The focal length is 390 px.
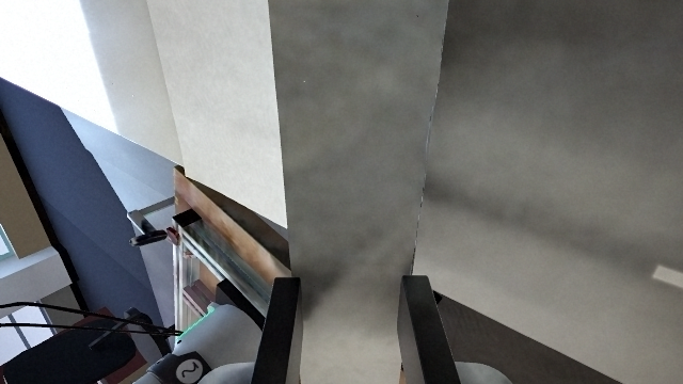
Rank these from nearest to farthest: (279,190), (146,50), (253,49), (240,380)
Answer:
(240,380), (253,49), (279,190), (146,50)

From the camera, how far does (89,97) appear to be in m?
0.451

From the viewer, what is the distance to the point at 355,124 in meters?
0.086

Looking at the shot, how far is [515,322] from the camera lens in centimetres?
20.2

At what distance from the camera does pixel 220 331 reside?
1.910 feet

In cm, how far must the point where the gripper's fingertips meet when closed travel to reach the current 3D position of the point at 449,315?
140.7

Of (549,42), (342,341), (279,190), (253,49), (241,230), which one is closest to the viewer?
(342,341)

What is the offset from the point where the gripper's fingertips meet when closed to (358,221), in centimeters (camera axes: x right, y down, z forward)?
(0.1, -2.5, -1.3)

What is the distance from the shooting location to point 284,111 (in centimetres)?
8.4

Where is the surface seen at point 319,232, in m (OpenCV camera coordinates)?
(-0.006, 0.010, 0.100)

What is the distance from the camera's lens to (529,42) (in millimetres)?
149

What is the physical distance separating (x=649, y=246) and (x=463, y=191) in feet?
0.246

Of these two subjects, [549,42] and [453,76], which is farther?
[453,76]

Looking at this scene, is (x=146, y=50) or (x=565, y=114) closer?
(x=565, y=114)

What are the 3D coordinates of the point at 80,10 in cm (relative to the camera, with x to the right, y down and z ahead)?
(-25.4, -17.7, 37.7)

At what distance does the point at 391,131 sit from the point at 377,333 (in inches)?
2.62

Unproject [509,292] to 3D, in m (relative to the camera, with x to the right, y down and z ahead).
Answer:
(0.086, 0.051, 0.198)

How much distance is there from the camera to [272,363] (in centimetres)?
8.1

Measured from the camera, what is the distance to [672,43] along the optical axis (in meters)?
0.124

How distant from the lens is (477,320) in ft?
4.363

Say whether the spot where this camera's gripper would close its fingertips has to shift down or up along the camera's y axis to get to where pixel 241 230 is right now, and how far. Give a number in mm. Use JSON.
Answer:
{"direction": "down", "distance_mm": 32}

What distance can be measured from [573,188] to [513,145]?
0.095 ft

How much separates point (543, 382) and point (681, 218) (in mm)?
1379

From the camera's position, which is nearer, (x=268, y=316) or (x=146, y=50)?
(x=268, y=316)

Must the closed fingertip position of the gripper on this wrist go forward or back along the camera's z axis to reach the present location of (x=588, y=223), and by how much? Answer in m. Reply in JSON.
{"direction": "forward", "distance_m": 0.049}

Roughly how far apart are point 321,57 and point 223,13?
0.199 metres

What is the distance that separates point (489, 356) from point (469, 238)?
136.3 cm
